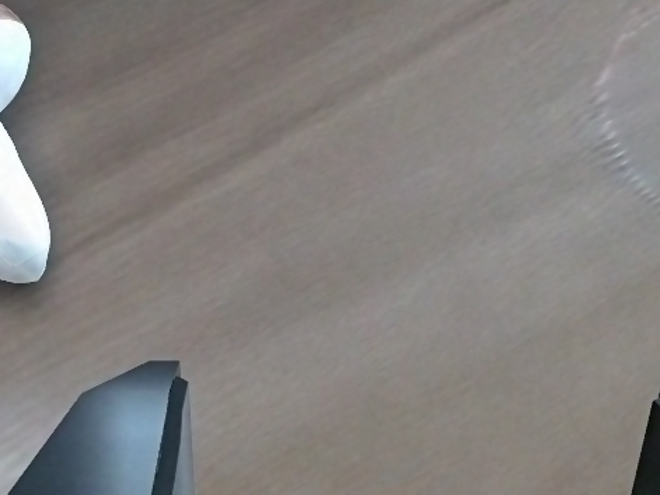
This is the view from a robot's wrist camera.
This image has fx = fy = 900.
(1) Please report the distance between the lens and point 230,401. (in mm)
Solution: 241 millimeters
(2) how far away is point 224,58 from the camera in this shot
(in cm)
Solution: 28.5 centimeters
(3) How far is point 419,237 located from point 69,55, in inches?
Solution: 4.9 inches
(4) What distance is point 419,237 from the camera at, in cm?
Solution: 26.9 centimeters
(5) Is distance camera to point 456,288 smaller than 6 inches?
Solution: no
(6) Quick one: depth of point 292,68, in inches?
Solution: 11.3 inches
